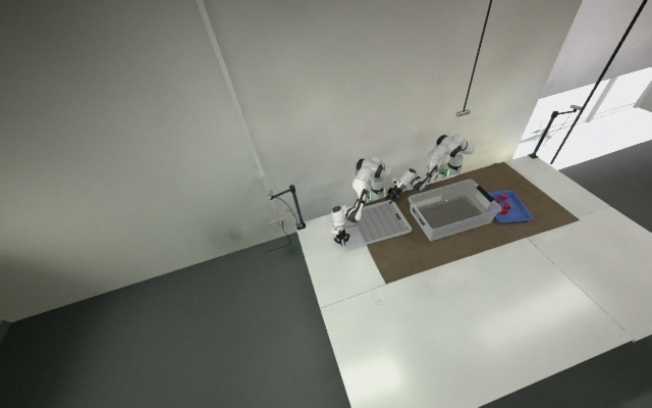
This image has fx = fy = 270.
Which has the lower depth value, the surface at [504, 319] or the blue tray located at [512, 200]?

The surface at [504, 319], by the look of it.

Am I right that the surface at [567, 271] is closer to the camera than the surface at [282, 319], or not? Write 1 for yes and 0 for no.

1

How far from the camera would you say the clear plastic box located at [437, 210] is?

Looks like 233 centimeters.

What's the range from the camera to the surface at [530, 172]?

About 252 centimeters from the camera.

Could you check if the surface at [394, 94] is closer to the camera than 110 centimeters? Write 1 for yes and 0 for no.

0

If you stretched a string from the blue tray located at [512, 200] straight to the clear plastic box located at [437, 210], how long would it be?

Straight line: 63 centimeters.

